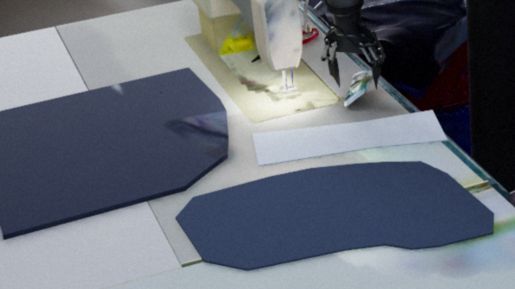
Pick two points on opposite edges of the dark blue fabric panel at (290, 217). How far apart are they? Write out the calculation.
Actual size ≈ 45.7 cm
Opposite edges: (184, 231), (472, 195)
Size in pixels = sqrt((472 - 184)^2 + (231 - 195)^2) = 290 px
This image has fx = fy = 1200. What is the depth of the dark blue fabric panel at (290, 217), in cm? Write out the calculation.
Distance = focal length * actual size / size in pixels = 1200 * 45.7 / 290 = 189.1 cm
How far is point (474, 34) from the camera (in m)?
2.551
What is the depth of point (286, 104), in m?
2.263
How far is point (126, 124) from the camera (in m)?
2.220
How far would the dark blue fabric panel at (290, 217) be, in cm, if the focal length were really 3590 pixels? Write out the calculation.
Distance = focal length * actual size / size in pixels = 3590 * 45.7 / 290 = 565.7 cm
